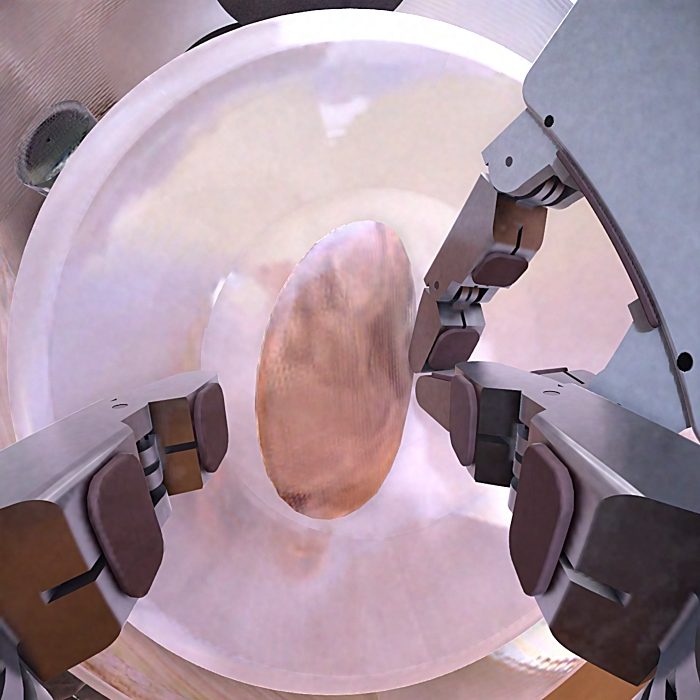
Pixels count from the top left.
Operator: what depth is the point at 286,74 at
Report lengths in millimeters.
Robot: 106 millimeters
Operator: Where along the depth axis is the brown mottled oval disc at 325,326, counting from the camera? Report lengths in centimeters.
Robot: 15.5 centimeters
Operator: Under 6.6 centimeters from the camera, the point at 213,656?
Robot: no
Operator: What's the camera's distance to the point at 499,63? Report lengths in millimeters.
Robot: 112 millimeters
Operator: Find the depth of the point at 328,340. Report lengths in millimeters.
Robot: 157 millimeters
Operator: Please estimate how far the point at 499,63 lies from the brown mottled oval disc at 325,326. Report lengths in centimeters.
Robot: 15.8 centimeters
